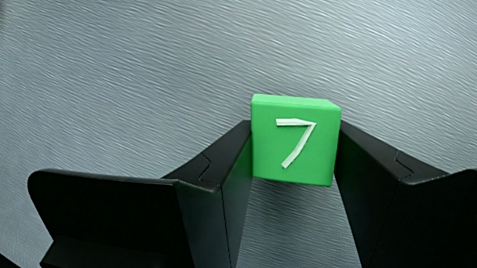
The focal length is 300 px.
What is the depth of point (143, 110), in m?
0.143
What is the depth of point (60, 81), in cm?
14.2
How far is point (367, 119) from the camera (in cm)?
14.2
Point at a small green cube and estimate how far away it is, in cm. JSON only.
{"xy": [289, 123], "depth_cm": 9.5}
